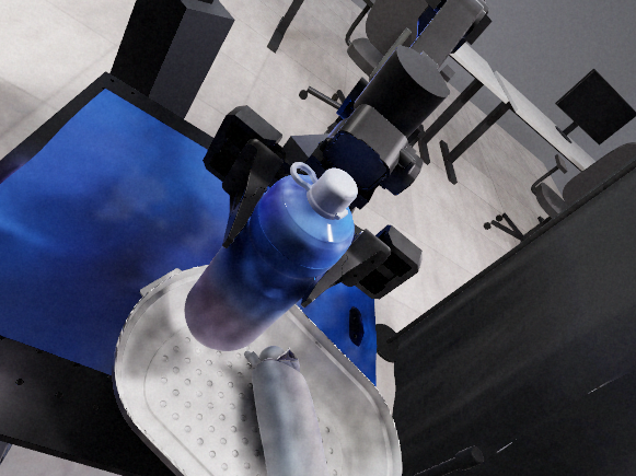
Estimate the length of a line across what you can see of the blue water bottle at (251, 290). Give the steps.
True span ≈ 7.0 cm
Edges: (214, 256), (280, 317)
Span in pixels = √((280 − 214)² + (317 − 256)²) = 90 px
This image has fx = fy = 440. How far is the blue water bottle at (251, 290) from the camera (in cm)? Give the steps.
Distance = focal length × true span ÷ span in pixels = 440 × 7.0 ÷ 90 = 34.2 cm
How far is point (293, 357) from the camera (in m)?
0.512
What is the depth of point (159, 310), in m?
0.439
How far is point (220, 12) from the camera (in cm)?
100.7
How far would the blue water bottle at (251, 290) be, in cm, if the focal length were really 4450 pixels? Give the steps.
Distance = focal length × true span ÷ span in pixels = 4450 × 7.0 ÷ 90 = 346.1 cm
